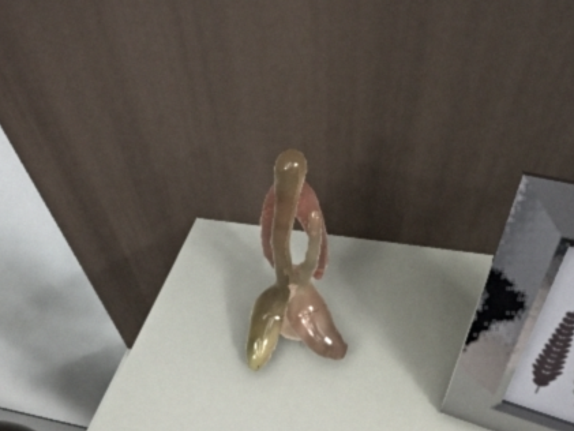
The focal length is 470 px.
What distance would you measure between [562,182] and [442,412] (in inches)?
8.86

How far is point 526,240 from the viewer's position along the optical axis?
32.0 cm

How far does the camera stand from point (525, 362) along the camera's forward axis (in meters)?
0.357

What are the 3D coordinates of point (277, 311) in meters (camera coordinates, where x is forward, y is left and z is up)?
(0.447, 0.009, -0.093)

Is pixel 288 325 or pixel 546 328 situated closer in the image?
pixel 546 328

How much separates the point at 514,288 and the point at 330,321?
0.172 metres

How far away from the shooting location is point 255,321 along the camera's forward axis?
44.9 cm

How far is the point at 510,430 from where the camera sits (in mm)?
386

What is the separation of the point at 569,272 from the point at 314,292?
0.692 ft

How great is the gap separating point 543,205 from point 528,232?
0.021 metres

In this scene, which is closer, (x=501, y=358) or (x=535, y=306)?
(x=535, y=306)

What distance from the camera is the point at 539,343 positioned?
13.67 inches

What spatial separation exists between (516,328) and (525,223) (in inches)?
3.23

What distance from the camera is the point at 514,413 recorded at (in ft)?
1.220

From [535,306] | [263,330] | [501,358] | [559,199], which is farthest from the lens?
[263,330]

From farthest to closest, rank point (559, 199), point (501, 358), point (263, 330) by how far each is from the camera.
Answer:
1. point (263, 330)
2. point (501, 358)
3. point (559, 199)

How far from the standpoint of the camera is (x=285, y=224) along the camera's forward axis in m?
0.380

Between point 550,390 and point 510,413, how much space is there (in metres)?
0.036

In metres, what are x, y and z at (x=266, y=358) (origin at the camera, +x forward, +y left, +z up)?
(0.443, 0.020, -0.137)

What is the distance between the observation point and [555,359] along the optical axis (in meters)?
0.347

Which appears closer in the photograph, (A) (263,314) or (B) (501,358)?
(B) (501,358)

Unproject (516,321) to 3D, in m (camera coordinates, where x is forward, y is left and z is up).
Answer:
(0.342, -0.167, -0.077)

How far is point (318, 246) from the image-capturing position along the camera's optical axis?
0.382 metres
